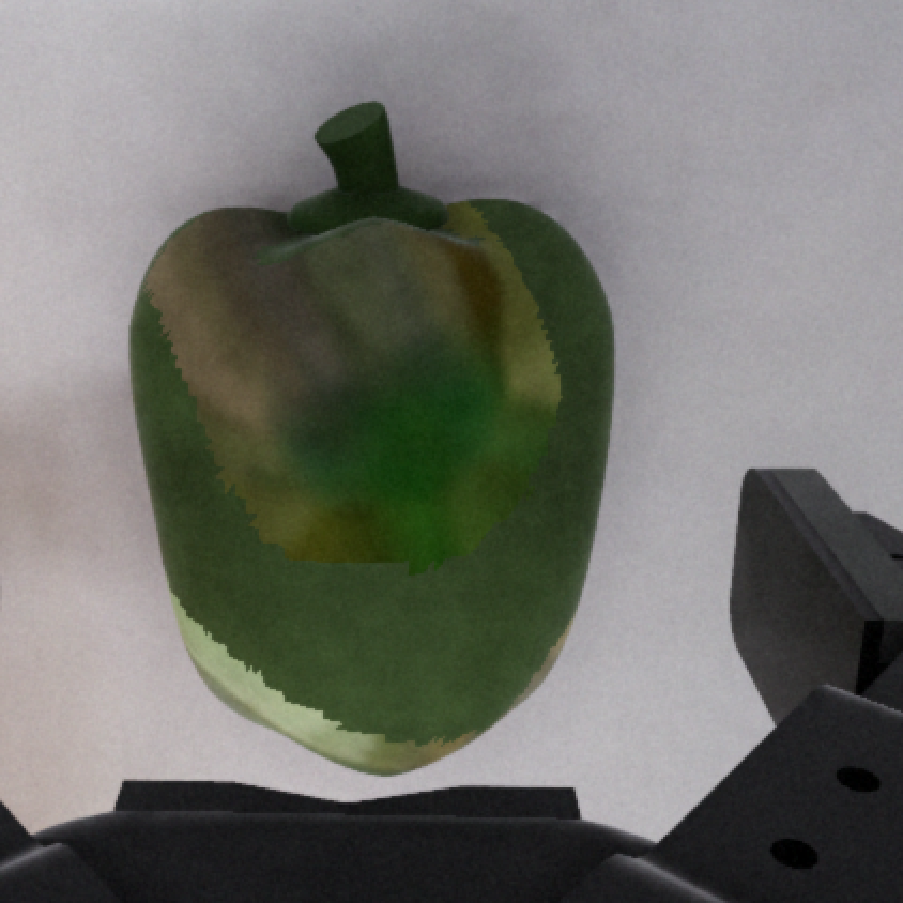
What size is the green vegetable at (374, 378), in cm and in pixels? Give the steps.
Real size ≈ 8.3 cm
Endpoints: (325, 122), (448, 755)
Size in pixels = √((448 - 325)² + (755 - 122)²) = 645 px
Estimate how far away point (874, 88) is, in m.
0.19
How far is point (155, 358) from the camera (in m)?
0.16
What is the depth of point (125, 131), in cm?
19.2
